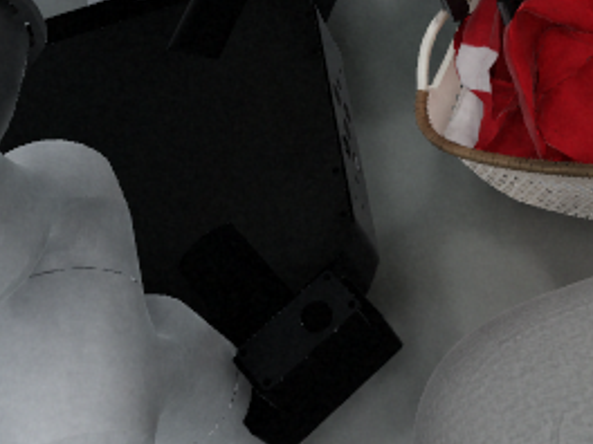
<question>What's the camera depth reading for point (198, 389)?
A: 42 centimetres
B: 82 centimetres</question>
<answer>B</answer>
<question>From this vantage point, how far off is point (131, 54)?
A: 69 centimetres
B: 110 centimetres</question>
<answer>B</answer>
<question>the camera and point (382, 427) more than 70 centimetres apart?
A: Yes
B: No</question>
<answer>A</answer>
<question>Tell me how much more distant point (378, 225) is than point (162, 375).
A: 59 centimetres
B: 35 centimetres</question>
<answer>B</answer>
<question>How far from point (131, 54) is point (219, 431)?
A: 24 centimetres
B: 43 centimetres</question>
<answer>B</answer>
